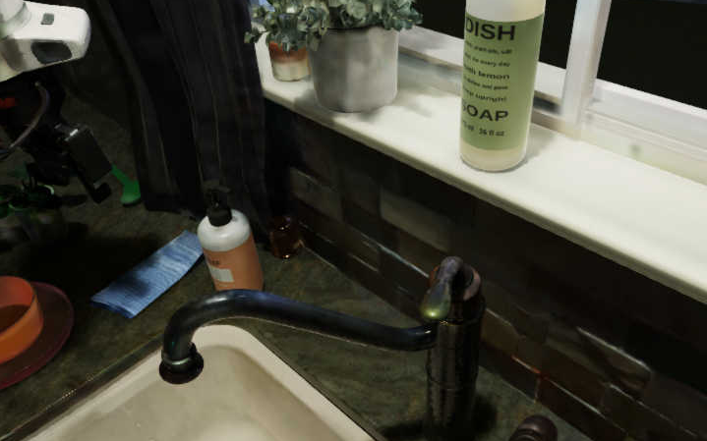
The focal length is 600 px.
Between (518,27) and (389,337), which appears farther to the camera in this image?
(389,337)

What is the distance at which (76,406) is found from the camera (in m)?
0.74

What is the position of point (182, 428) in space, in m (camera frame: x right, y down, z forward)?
(-0.240, 0.293, 0.849)

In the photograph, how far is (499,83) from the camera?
0.48 meters

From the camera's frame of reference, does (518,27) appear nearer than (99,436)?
Yes

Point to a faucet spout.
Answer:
[198,313]

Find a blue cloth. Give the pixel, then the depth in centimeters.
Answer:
(162,270), 86.4 centimeters

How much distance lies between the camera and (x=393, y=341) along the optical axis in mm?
520

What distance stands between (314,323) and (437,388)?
0.528 ft

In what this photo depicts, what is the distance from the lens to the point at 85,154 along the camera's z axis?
62.2 centimetres

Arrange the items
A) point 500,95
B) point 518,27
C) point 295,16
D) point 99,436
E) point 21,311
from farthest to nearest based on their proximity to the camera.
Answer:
point 21,311, point 99,436, point 295,16, point 500,95, point 518,27

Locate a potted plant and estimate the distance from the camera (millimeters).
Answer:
(347, 12), 554 millimeters

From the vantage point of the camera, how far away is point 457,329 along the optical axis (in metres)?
0.50

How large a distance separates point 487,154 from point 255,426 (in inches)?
22.22

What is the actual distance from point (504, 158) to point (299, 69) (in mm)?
290

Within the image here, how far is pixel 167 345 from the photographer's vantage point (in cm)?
46.1

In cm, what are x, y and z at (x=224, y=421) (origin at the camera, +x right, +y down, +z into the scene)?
(-18.9, 29.6, 88.6)

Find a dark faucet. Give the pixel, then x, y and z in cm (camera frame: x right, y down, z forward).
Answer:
(444,299), at (6.2, 5.3, 40.2)

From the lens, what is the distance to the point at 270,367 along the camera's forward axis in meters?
0.77

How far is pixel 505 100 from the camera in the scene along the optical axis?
0.49 metres

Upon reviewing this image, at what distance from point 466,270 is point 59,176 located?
634 millimetres
